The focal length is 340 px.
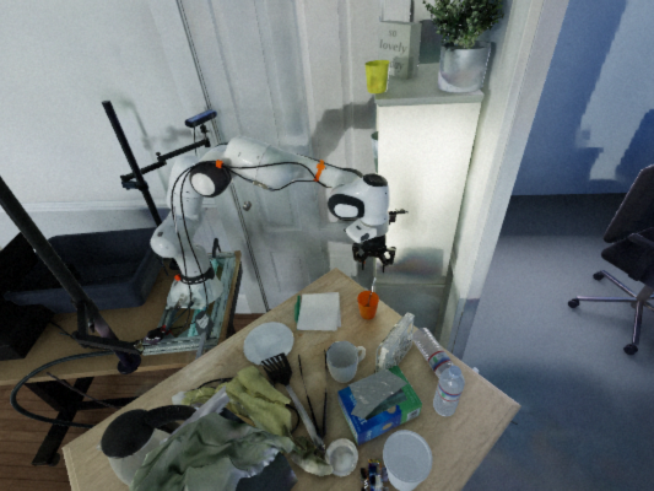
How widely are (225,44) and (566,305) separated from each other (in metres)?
2.554

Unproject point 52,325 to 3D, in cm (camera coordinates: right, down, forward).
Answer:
(-111.8, 32.8, 142.7)

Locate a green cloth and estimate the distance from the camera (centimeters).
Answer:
[241, 451], 74.1 centimeters

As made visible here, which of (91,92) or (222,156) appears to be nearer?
(222,156)

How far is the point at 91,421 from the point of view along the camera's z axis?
6.482 feet

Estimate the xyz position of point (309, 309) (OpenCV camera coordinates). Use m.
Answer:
(-0.063, 0.243, 1.298)

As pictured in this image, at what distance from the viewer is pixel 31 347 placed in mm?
1341

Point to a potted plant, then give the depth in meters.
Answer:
(454,15), 0.877 meters

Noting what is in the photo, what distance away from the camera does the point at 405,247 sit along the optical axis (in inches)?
52.70

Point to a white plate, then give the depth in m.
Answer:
[275, 335], 1.221 m

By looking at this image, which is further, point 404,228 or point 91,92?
point 91,92

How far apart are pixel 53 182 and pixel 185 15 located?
1.248 metres

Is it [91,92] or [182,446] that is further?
[91,92]

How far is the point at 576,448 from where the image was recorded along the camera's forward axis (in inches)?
65.00

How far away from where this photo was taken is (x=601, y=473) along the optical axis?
1565 mm

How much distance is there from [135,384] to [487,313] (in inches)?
90.67

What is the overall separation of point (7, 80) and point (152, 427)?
1.763 metres

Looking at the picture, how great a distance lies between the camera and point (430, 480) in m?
0.859

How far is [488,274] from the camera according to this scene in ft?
8.508

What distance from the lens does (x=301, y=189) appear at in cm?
184.1

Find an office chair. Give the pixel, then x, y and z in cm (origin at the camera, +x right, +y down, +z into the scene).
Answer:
[652,254], at (168.3, 4.8, 174.5)
